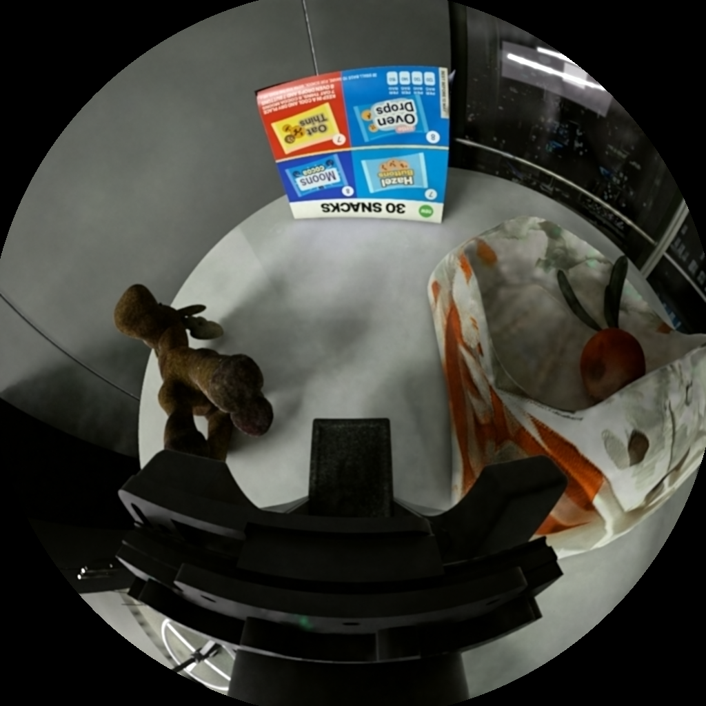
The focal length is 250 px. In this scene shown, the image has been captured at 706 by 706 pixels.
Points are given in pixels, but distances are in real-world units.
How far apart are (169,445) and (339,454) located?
0.105m

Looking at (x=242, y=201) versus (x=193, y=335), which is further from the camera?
(x=242, y=201)

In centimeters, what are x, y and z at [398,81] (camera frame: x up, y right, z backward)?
(30.8, 5.1, -16.2)

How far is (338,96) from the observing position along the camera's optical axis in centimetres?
18.7

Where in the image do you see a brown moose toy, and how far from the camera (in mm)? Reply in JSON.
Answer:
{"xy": [187, 392], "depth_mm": 171}

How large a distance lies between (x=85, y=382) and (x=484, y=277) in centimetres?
91.8

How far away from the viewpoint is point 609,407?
8.9 centimetres

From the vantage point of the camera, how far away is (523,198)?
15.04 inches

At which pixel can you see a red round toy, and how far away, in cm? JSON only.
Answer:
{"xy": [617, 360], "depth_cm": 12.8}

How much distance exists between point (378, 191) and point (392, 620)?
0.393m

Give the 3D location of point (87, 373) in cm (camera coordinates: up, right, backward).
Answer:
(-5.5, -72.5, -40.9)

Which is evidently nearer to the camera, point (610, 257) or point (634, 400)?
point (634, 400)

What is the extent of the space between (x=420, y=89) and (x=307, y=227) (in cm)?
26.2

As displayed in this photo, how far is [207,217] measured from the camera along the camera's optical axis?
51.4cm

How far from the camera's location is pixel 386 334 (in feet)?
0.787

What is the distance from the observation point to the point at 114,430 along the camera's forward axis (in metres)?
0.542

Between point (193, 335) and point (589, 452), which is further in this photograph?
point (193, 335)

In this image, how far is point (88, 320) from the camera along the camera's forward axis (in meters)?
0.369

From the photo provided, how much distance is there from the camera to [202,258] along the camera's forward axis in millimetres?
573
